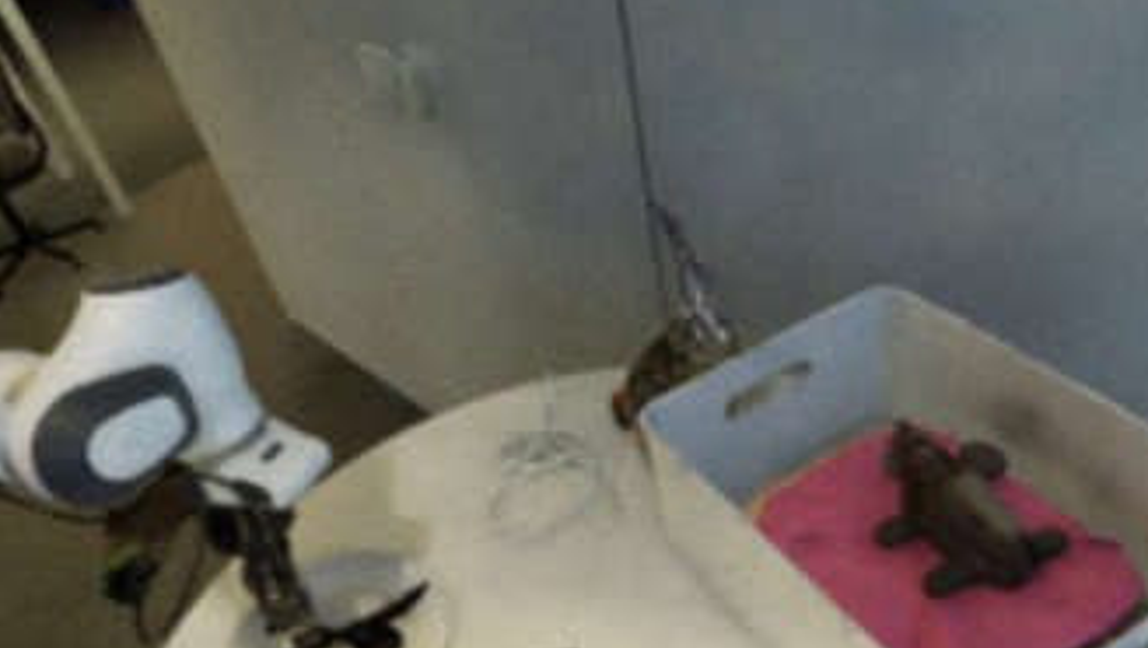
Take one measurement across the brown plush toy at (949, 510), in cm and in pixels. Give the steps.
Real span ≈ 14.4 cm
Edges: (891, 437), (1012, 588)
Span in pixels = sqrt((1012 - 891)^2 + (588 - 437)^2) = 193 px
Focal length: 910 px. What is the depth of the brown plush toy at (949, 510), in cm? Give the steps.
Distance = focal length * real span / span in pixels = 910 * 14.4 / 193 = 67.9 cm
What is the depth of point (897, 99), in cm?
101.2
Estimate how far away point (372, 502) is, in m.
1.018
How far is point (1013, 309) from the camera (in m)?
1.058
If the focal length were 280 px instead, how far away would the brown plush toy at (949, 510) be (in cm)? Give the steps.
Distance = focal length * real span / span in pixels = 280 * 14.4 / 193 = 20.9 cm
